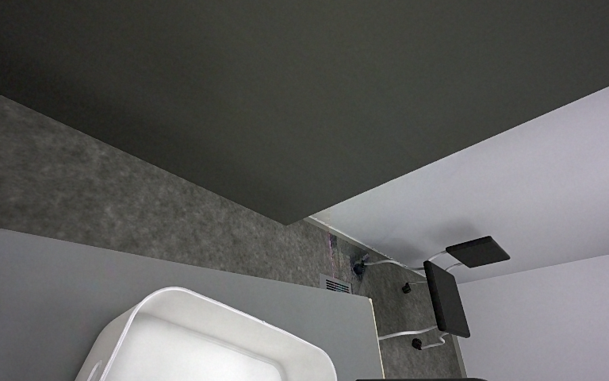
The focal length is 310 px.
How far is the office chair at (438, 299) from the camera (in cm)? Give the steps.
Actual span: about 46.3 cm
Endpoints: (430, 257), (446, 334)
Span in pixels = sqrt((446 - 430)^2 + (334 - 257)^2) = 79 px
Distance = focal length * actual span / span in pixels = 310 * 46.3 / 79 = 181.7 cm
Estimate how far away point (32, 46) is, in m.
0.84
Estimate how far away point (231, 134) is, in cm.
114.4
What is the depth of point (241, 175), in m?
1.36
